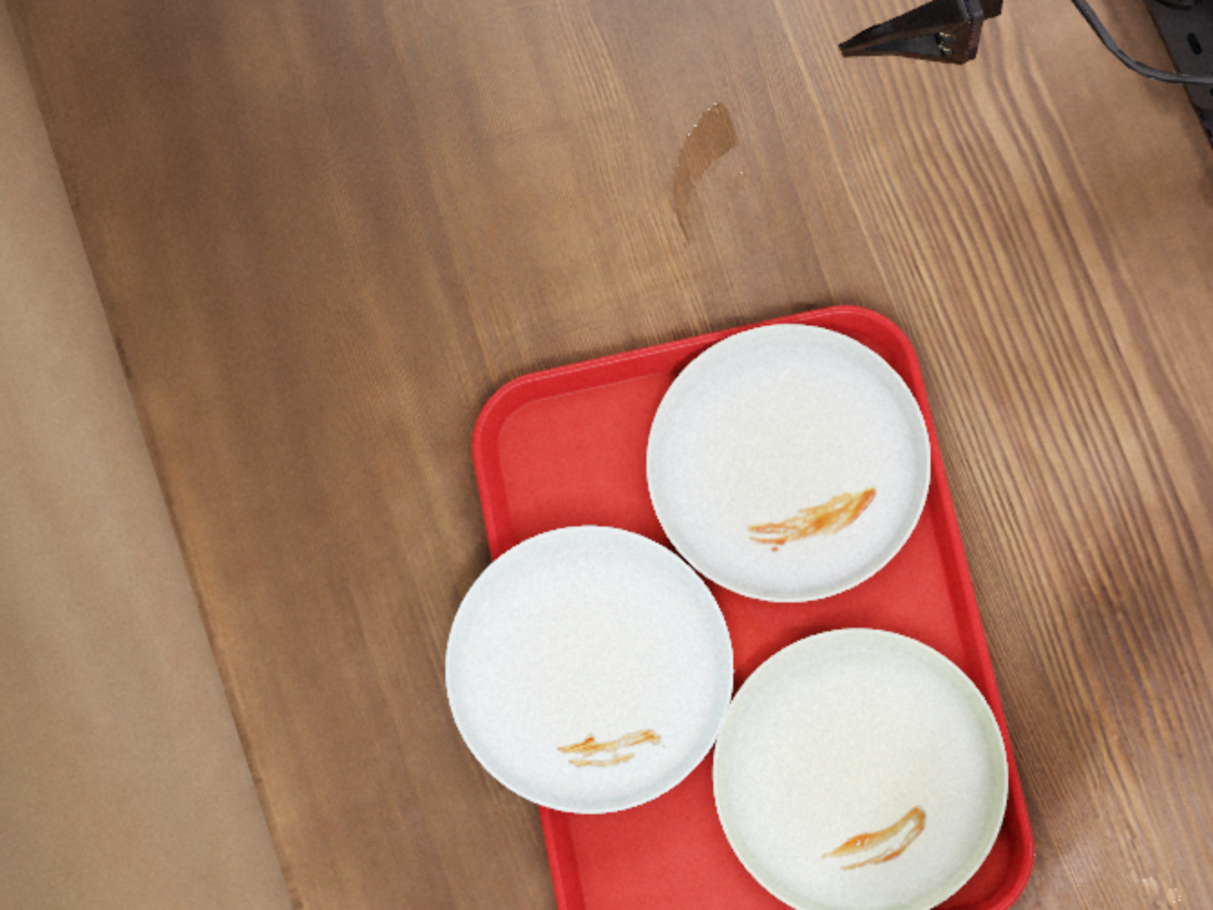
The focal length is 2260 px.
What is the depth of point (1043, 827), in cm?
142.3
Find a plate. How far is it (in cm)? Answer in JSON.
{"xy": [884, 807], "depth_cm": 143.1}
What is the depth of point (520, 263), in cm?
154.7
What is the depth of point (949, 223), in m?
1.518
